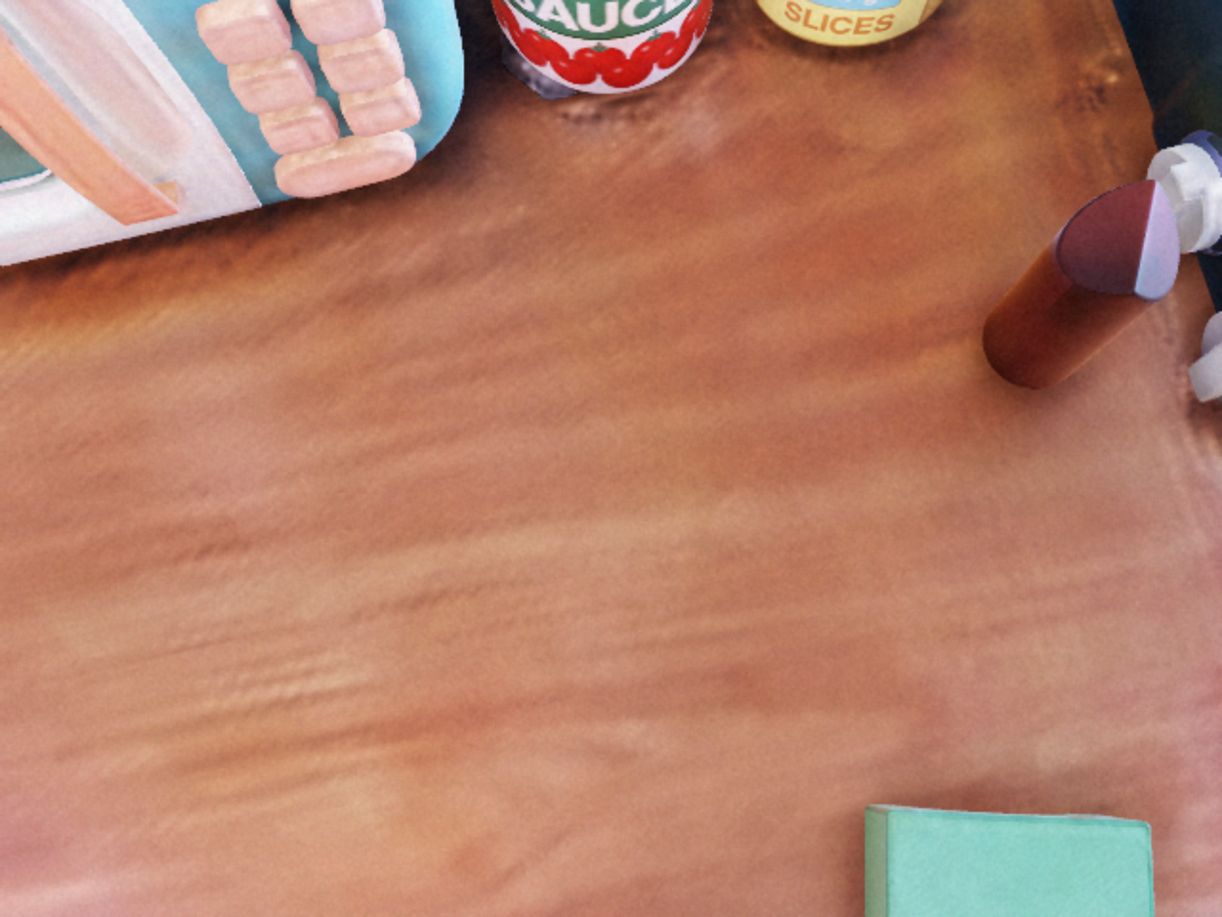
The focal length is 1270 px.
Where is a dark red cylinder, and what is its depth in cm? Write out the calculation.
Pixel: (1125, 264)
Edge pixels: (1048, 242), (1122, 332)
Apparent size = √((1122 - 1048)² + (332 - 242)²) = 117 px
True size ≈ 2.8 cm
Distance from the camera = focal length · true size / apparent size = 1270 · 2.8 / 117 = 30.4 cm
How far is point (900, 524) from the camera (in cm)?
34.6
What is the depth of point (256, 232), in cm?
36.7
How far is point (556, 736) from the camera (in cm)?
33.5
